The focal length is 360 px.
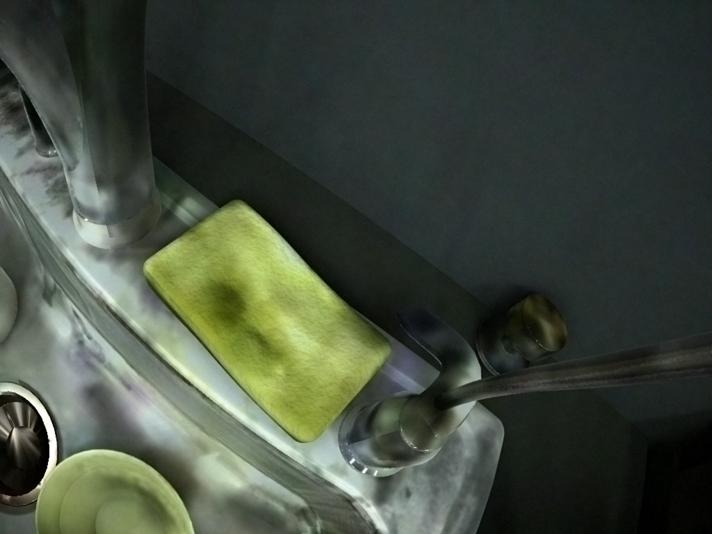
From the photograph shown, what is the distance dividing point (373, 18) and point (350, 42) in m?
0.020

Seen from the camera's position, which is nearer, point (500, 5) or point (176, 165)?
point (500, 5)

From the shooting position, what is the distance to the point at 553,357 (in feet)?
0.828

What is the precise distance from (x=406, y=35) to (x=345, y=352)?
0.532 feet

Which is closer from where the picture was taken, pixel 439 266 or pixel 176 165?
pixel 176 165

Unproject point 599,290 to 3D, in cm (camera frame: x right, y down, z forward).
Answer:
(15.7, 1.5, 19.8)

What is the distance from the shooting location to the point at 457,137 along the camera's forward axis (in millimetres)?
187

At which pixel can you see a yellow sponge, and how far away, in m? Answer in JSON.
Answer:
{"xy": [311, 345], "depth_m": 0.159}

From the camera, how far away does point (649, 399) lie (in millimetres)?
225

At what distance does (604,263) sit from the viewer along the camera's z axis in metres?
0.186

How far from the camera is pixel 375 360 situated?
0.165 meters

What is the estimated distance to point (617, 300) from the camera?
19.5 centimetres

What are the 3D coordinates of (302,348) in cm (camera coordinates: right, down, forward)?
(-2.4, 3.6, 15.7)

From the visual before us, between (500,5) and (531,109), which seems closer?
(500,5)

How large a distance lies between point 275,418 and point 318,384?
2.4cm

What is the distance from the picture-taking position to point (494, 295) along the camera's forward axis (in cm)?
24.5

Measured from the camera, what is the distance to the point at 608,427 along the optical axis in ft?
0.777

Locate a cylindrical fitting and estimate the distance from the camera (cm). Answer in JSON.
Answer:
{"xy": [521, 345], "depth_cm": 20.1}

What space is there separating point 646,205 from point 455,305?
0.141 meters
